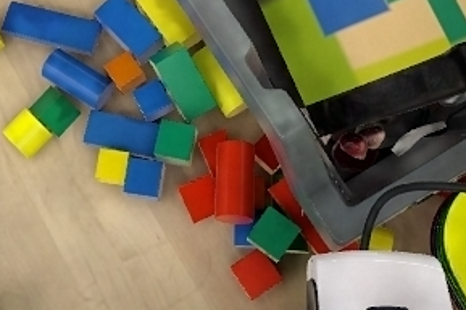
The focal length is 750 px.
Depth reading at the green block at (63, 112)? about 66 cm
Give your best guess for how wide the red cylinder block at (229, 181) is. about 3 cm
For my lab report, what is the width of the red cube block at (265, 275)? about 3 cm
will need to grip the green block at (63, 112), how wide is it about 4 cm
